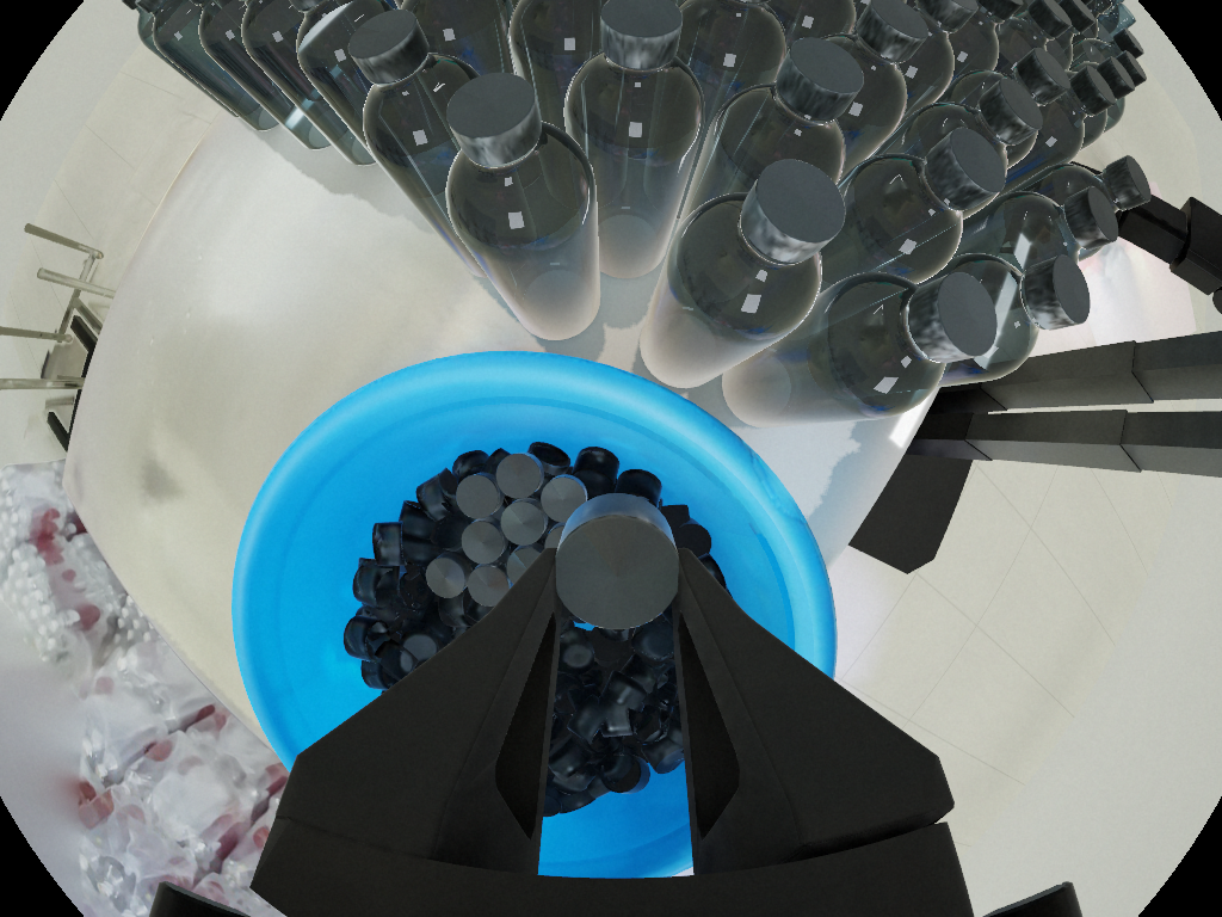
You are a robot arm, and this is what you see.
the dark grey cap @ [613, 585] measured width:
2.6 cm
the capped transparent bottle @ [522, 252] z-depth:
17.1 cm
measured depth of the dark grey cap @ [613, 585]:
10.2 cm
